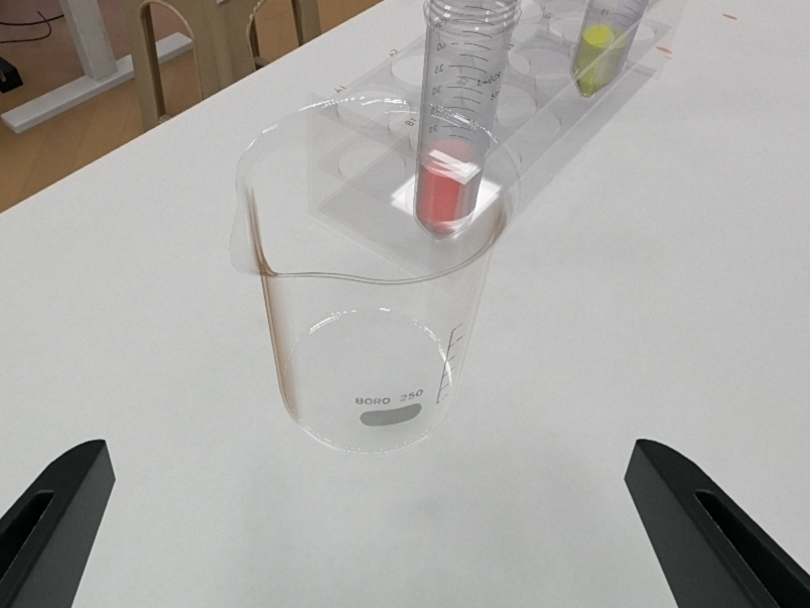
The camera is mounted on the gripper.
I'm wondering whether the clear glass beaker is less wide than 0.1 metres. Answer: Yep
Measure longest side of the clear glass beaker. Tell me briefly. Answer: Roughly 0.114 metres.
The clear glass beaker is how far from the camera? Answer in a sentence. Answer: It's 0.235 metres away.
